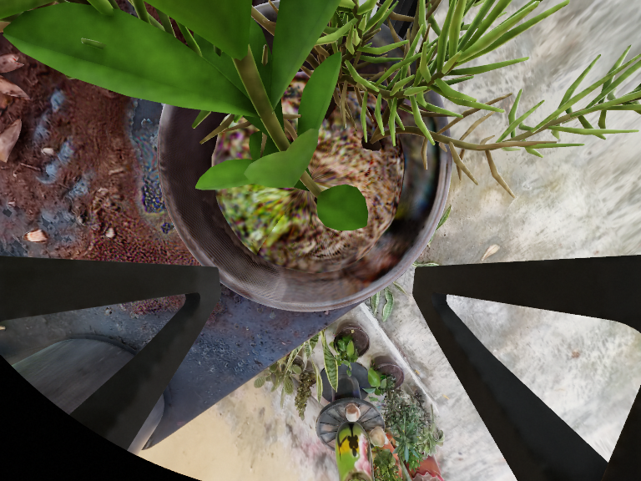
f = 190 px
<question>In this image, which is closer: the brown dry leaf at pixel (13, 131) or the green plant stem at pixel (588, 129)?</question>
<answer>the green plant stem</answer>
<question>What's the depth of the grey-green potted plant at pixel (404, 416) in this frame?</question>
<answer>approx. 86.6 cm</answer>
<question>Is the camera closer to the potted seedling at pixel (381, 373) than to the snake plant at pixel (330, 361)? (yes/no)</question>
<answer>no</answer>
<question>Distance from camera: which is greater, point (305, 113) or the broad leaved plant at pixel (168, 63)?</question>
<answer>point (305, 113)</answer>
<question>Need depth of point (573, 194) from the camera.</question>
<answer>approx. 92.4 cm</answer>
